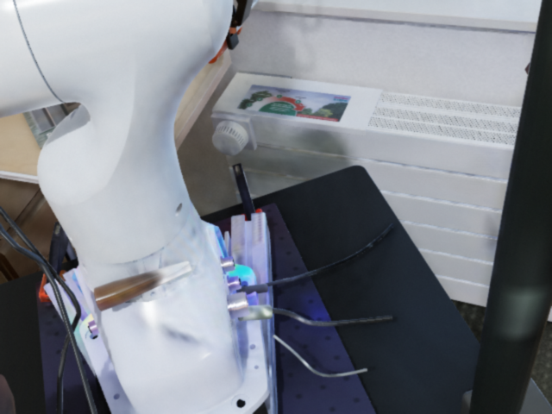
- From where this photo was taken, how far away is the point at (297, 308)?
- 718mm
- Camera distance of the point at (47, 373)?
- 703mm
- distance camera the point at (422, 379)
- 660mm
- Please compare the point at (20, 140) and the point at (141, 344) and say which is nearer to the camera.
- The point at (141, 344)
- Is the point at (222, 221) less than 1400mm away from where the picture was taken? Return a boolean.
- True
- Estimate the distance between the camera and the point at (12, 264).
- 1251mm
- Give the 3D distance separating the point at (222, 221) and the point at (297, 308).
- 169mm
